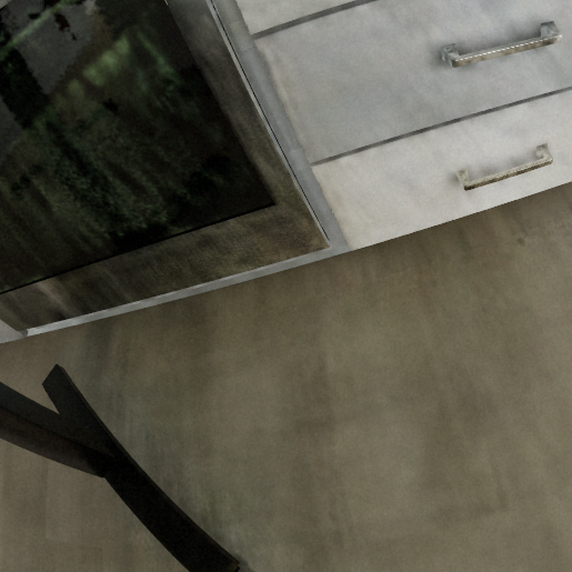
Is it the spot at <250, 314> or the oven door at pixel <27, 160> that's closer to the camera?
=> The oven door at pixel <27, 160>, it seems.
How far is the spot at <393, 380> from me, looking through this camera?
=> I'd estimate 700 mm.
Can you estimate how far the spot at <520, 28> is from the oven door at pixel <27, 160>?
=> 658 mm or so.
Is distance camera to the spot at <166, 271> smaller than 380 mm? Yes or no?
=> No
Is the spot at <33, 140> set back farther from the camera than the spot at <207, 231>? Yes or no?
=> No
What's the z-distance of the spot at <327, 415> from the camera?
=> I'd estimate 717 mm.
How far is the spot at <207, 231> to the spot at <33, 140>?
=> Somewhere around 282 mm.
